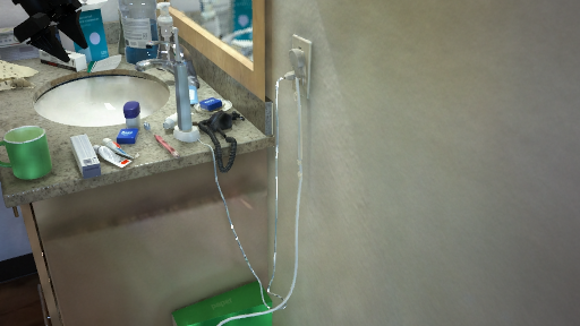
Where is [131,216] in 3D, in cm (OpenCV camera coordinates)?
(-35.0, 11.9, 120.9)

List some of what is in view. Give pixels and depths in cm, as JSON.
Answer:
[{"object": "electric toothbrush", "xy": [181, 110], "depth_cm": 119.8}, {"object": "blue lidded container", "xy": [131, 114], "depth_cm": 124.6}, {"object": "clear plastic bag", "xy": [93, 66], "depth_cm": 164.8}, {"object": "green mug", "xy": [25, 155], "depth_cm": 104.2}, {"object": "cream dashed cloth", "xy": [15, 70], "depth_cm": 155.7}, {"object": "white long box", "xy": [86, 168], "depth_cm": 106.9}]

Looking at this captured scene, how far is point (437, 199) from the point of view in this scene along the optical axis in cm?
79.9

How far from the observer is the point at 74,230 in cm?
115.6

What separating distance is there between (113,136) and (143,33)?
1.628ft

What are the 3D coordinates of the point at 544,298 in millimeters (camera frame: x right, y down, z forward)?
(309, 164, 664)

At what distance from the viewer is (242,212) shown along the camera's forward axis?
1357 mm

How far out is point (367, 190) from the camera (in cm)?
96.2

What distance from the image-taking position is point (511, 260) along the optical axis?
0.70 meters

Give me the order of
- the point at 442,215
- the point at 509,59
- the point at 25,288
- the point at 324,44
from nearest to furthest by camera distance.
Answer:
the point at 509,59
the point at 442,215
the point at 324,44
the point at 25,288

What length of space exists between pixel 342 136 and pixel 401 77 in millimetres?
213

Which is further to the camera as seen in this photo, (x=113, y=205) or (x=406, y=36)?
(x=113, y=205)

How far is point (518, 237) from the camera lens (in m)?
0.68

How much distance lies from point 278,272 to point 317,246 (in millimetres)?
283

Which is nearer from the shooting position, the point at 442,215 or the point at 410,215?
the point at 442,215

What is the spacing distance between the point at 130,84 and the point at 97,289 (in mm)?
682

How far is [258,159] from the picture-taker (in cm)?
130.9

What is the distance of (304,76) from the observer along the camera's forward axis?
105.0cm
